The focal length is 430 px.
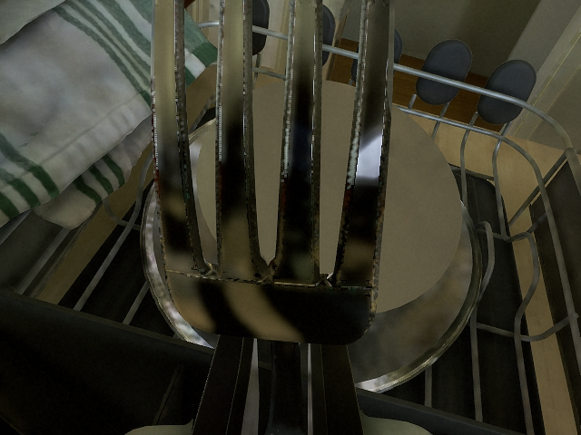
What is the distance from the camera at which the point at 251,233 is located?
4.7cm

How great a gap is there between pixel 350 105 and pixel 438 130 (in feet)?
0.95

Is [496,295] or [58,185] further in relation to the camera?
[496,295]

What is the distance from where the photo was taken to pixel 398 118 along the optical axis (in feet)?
0.95

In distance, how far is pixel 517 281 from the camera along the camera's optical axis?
0.34 meters

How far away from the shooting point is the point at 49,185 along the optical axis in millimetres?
213

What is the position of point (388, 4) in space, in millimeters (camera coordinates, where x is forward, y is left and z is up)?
(37, -8, 18)

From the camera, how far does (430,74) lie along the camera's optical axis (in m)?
0.36

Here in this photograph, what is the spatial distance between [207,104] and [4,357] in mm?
286

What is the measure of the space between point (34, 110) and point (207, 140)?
0.288ft

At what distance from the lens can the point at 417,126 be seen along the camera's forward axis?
0.955ft

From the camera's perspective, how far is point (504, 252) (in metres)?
0.36

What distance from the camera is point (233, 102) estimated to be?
41 millimetres

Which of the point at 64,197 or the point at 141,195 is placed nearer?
the point at 64,197

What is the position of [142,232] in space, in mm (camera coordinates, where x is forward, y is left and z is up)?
(282, 96, -10)

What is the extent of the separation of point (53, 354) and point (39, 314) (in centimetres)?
2.8

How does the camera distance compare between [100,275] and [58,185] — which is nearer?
[58,185]
